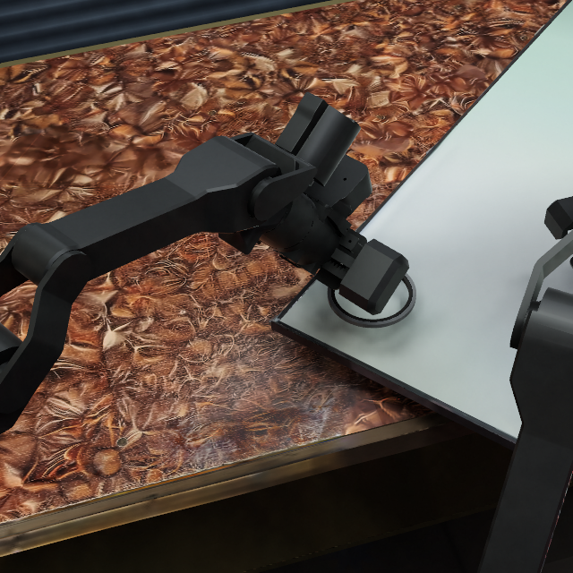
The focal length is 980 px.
The camera sees the dark grey ring seen at (x=337, y=307) at a depth of 987 millimetres.
The 3D distance between the dark grey ring seen at (x=337, y=307) and pixel (x=303, y=230) comes to 145 millimetres.
For pixel (x=506, y=381) versus pixel (x=441, y=480), closer to the camera is pixel (x=506, y=381).
Along the camera's viewing axis, pixel (x=352, y=467) is 1888 millimetres out.
In the comparison between pixel (x=336, y=280) and pixel (x=566, y=471), the closer to the camera is pixel (x=566, y=471).
Taking depth into account, pixel (x=352, y=467) and pixel (x=506, y=381) are 979 millimetres apart.
Between pixel (x=445, y=172) and pixel (x=303, y=230), the lens is nearest to pixel (x=303, y=230).
